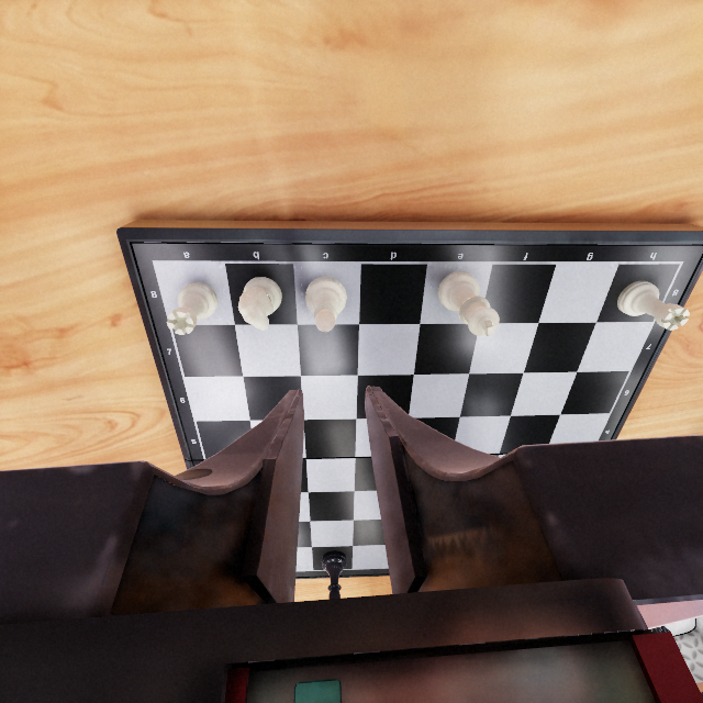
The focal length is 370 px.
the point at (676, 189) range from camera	183 millimeters
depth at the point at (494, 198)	181 millimeters
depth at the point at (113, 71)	150 millimeters
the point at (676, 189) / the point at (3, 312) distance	351 millimeters
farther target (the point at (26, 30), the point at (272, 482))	The point at (26, 30)
